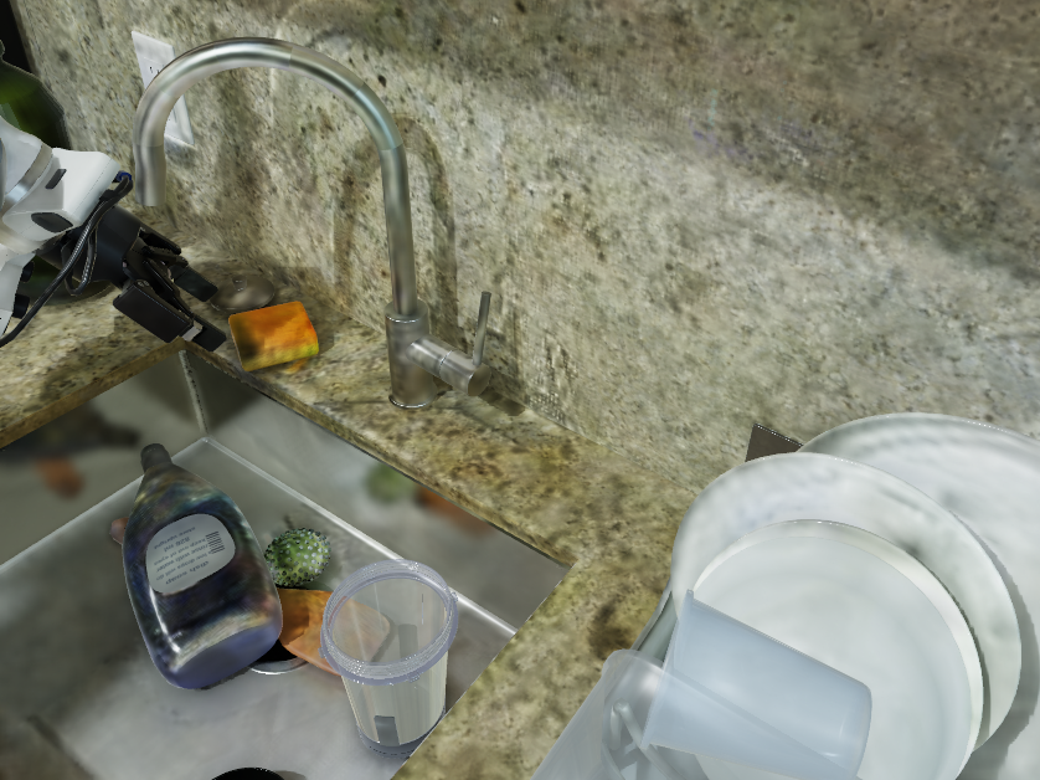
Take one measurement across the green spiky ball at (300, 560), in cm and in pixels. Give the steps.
True size: about 5.7 cm
Edge pixels: (289, 531), (309, 582)
Size in pixels = sqrt((309 - 289)^2 + (582 - 531)^2) = 55 px
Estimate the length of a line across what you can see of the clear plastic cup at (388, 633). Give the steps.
True size: about 16.6 cm
Edge pixels: (371, 751), (399, 558)
Size in pixels = sqrt((399 - 371)^2 + (751 - 558)^2) = 195 px
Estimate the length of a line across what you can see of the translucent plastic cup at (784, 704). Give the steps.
True size: about 9.4 cm
Edge pixels: (661, 667), (869, 730)
Size in pixels = sqrt((869 - 661)^2 + (730 - 667)^2) = 217 px
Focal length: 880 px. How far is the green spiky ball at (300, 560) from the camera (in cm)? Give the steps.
Depth = focal length * true size / size in pixels = 880 * 5.7 / 55 = 91.2 cm
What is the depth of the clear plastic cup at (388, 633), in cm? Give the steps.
Depth = focal length * true size / size in pixels = 880 * 16.6 / 195 = 74.9 cm
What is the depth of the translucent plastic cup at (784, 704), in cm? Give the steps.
Depth = focal length * true size / size in pixels = 880 * 9.4 / 217 = 38.1 cm
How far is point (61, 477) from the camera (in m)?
0.884
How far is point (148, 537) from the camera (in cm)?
83.9
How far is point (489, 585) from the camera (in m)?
0.841
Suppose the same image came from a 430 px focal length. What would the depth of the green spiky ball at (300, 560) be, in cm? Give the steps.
Depth = focal length * true size / size in pixels = 430 * 5.7 / 55 = 44.6 cm
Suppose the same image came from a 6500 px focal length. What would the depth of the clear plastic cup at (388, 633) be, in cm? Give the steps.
Depth = focal length * true size / size in pixels = 6500 * 16.6 / 195 = 553.3 cm
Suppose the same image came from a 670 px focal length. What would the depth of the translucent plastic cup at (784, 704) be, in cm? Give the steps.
Depth = focal length * true size / size in pixels = 670 * 9.4 / 217 = 29.0 cm
